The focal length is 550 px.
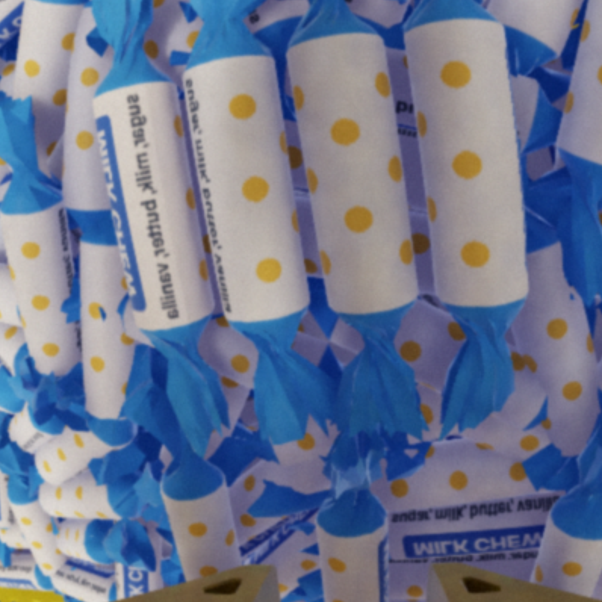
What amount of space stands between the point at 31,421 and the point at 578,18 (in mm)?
131

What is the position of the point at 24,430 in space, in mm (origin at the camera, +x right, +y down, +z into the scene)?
(-64, 28, 113)

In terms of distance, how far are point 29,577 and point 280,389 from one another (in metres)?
0.129

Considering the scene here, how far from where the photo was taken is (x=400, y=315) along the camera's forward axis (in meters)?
0.069

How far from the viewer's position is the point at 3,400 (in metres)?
0.107

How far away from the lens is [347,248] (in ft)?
0.216

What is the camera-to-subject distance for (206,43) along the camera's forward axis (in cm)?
6.5

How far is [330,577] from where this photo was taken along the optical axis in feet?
0.280

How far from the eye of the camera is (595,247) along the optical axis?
0.222 ft

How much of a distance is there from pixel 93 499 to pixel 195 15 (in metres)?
0.098

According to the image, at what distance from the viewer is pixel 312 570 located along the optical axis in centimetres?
10.3

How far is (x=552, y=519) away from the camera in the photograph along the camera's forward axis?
77 millimetres

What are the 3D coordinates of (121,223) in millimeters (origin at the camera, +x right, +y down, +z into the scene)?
(-25, -11, 73)

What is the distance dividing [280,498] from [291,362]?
0.103 feet

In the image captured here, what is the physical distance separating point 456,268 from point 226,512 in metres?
0.060

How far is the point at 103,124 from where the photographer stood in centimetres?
6.9

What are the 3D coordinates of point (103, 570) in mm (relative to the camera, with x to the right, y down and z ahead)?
(-56, 73, 133)

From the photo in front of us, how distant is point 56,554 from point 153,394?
0.092m
